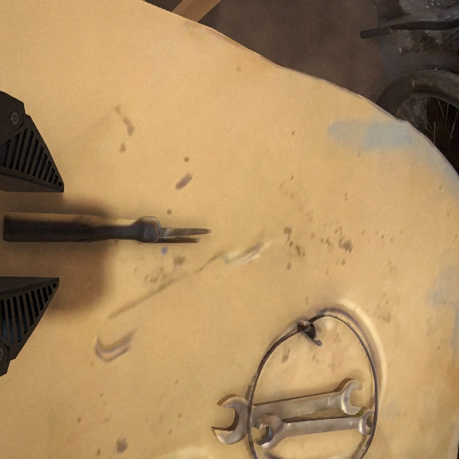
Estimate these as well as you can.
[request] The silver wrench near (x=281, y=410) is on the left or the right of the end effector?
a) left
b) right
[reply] b
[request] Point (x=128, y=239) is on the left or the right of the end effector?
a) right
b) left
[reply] a
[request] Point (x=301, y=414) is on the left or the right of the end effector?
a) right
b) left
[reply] a
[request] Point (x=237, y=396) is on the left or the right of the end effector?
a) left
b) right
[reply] b
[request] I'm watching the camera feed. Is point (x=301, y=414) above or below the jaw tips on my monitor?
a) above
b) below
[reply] b
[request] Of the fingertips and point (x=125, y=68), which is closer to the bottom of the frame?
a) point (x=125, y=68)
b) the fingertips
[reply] b
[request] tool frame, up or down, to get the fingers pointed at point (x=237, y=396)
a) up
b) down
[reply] b
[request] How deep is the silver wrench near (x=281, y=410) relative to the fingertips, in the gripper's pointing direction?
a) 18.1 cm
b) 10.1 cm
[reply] b
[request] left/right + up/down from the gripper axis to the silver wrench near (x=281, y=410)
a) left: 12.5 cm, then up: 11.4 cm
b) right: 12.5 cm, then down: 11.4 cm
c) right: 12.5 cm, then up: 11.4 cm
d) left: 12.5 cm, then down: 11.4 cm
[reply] b
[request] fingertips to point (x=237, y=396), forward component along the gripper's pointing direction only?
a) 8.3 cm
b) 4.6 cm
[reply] a
